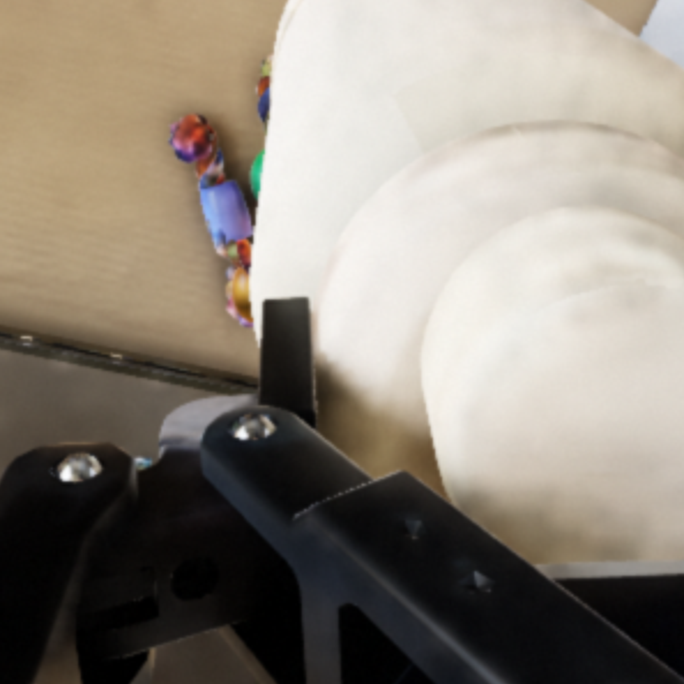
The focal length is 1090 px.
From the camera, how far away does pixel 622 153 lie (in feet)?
0.464

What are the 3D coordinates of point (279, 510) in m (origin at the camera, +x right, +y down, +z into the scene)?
(-0.006, 0.016, 0.106)

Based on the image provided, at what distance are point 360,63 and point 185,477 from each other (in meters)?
0.088

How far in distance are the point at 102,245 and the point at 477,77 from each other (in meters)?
0.305

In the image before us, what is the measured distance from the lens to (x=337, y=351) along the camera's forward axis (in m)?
0.144

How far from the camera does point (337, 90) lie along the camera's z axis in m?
0.176

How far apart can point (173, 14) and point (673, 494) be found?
0.329m

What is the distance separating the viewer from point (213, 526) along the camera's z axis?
117mm

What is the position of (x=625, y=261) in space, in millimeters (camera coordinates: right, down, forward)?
(31, -9, 118)

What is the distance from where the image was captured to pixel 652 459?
0.406ft

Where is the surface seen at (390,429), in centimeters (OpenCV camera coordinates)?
(0.6, 1.2, 14.6)

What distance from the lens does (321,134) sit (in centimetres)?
17.0

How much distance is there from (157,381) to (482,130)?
309mm

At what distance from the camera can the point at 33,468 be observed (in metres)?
0.115

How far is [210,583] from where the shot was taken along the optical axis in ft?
0.398

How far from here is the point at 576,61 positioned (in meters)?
0.163
